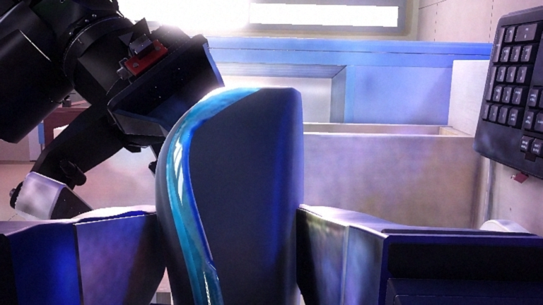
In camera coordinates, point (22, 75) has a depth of 32 cm.
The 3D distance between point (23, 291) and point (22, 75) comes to 28 cm.
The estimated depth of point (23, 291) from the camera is 8 cm.
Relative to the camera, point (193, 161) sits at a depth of 12 cm.
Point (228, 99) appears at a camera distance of 14 cm.
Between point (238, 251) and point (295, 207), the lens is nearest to point (238, 251).
